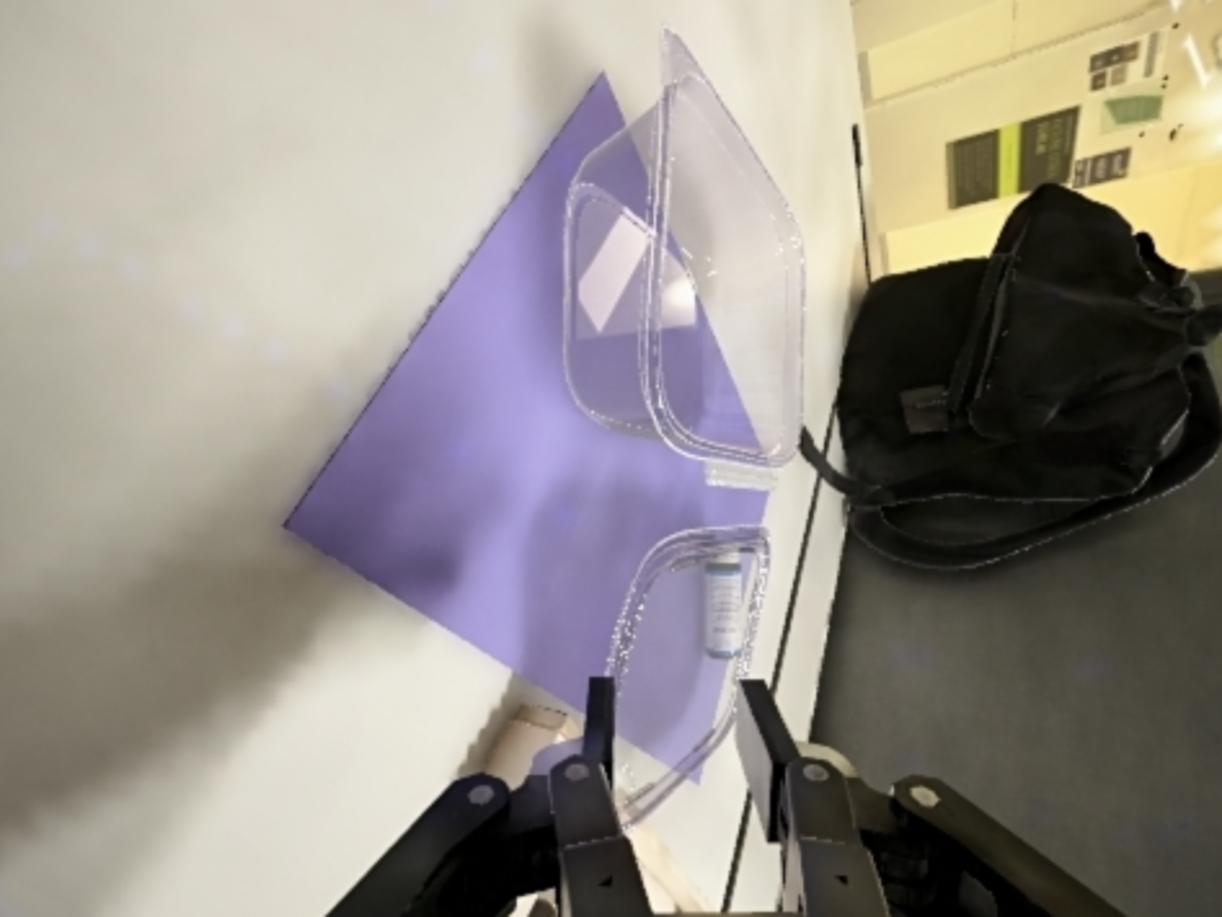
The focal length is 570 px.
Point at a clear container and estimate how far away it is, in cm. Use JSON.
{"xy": [735, 347], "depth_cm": 36.2}
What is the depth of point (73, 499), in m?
0.120
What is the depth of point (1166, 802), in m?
0.496
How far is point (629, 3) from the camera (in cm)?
29.3
